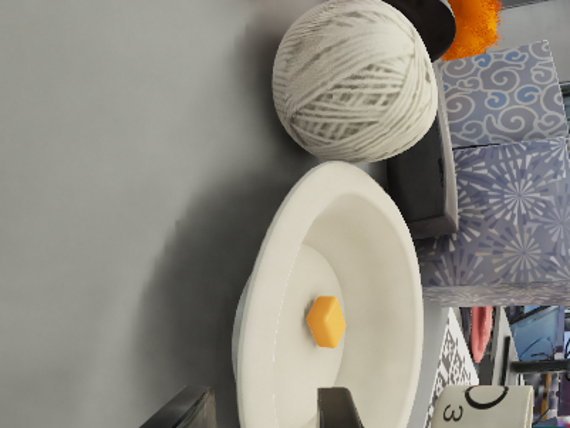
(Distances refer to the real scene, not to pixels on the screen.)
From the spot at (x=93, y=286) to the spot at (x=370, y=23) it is 13.8 cm.
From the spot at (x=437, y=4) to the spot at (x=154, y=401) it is 24.8 cm.
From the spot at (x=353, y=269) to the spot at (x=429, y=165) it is 9.0 cm.
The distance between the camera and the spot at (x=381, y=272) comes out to 22.5 cm.
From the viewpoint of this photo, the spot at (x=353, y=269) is 22.6 cm away.
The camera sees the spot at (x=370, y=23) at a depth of 15.5 cm.
